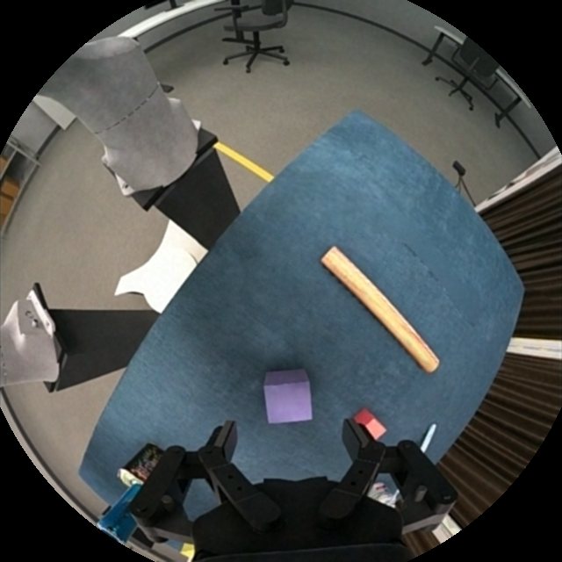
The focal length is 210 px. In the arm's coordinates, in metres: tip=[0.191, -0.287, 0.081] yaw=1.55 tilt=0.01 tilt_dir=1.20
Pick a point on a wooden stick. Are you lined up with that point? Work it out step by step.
Wooden stick: pixel (402, 326)
Where the gripper would land: (287, 393)
Error right in the picture ≈ 0.152 m
Error up in the picture ≈ 0.067 m
Picture right, in the arm's axes = (cos(yaw), sin(yaw)) = (cos(1.55), sin(1.55)) = (0.021, 1.000)
Picture up, in the arm's axes = (-sin(yaw), cos(yaw)) = (-1.000, 0.021)
Move = error right · picture right + error up · picture up = 0.152 · (0.021, 1.000) + 0.067 · (-1.000, 0.021) = (-0.064, 0.153) m
Target = tip + move = (0.191, -0.287) + (-0.064, 0.153) = (0.127, -0.134) m
Distance to move = √((-0.064)² + 0.153²) = 0.166 m
Lined up (within 0.02 m)? 0.166 ≥ 0.02, so no
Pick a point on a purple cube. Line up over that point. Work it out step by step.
Purple cube: pixel (296, 407)
Where the gripper would land: (287, 393)
Error right in the picture ≈ 0.010 m
Error up in the picture ≈ -0.020 m
Picture right, in the arm's axes = (cos(yaw), sin(yaw)) = (cos(1.55), sin(1.55)) = (0.021, 1.000)
Picture up, in the arm's axes = (-sin(yaw), cos(yaw)) = (-1.000, 0.021)
Move = error right · picture right + error up · picture up = 0.010 · (0.021, 1.000) + (-0.020) · (-1.000, 0.021) = (0.020, 0.010) m
Target = tip + move = (0.191, -0.287) + (0.020, 0.010) = (0.211, -0.277) m
Distance to move = √(0.020² + 0.010²) = 0.022 m
Lined up to begin with (within 0.02 m)? 0.022 ≥ 0.02, so no
